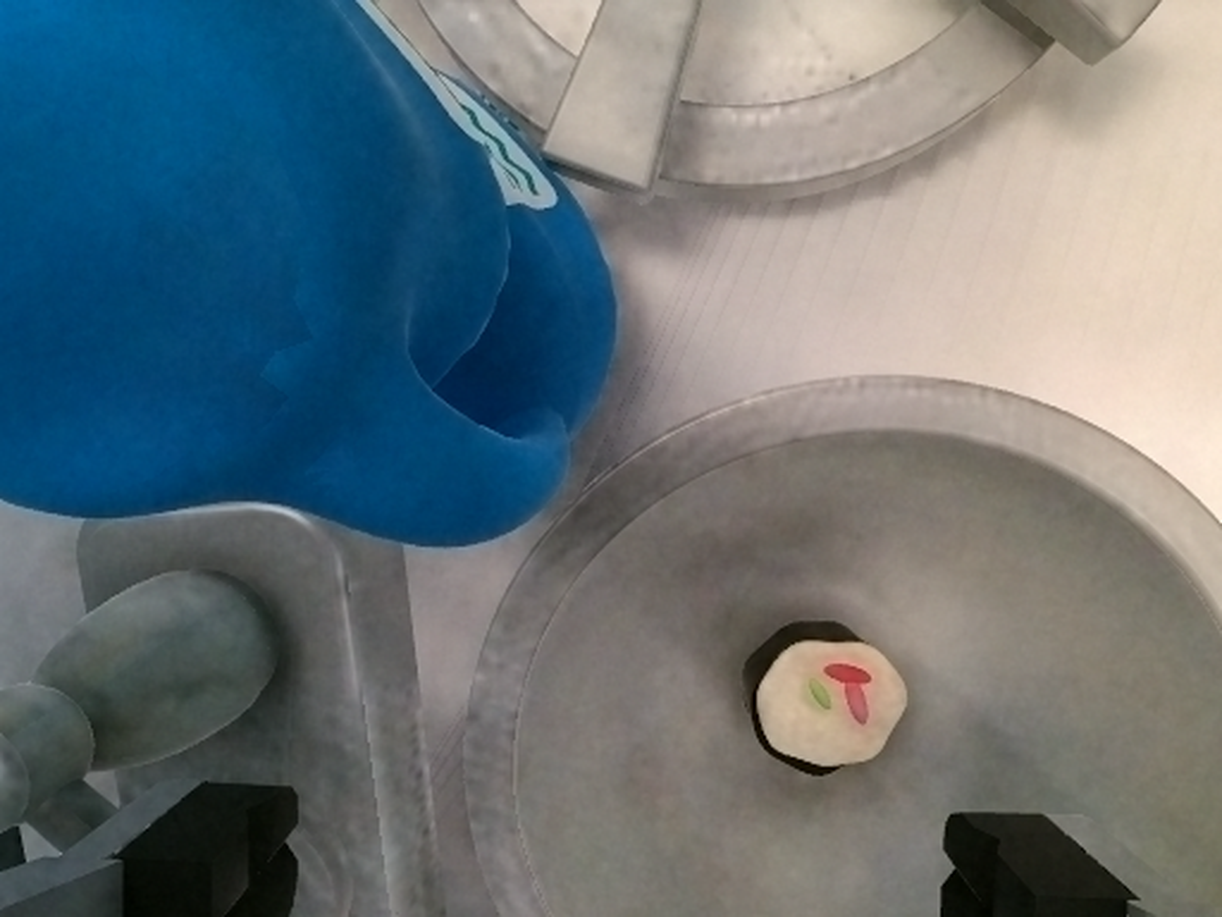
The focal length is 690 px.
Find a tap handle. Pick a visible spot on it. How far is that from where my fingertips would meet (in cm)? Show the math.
Where the fingertips would meet: pixel (618, 848), depth ≈ 8.3 cm
Tap handle: pixel (161, 631), depth ≈ 10.4 cm
Forward = object depth − fingertip depth = 10.4 − 8.3 = 2.1 cm
Right of the fingertips ≈ -6.9 cm
Down from the fingertips ≈ -2.1 cm
Straight-line distance = √(forward² + right² + down²) = √(2.1² + (-6.9)² + (-2.1)²) = 7.5 cm
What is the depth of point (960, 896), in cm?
7.8
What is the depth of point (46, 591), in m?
0.145
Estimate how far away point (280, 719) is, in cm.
12.8
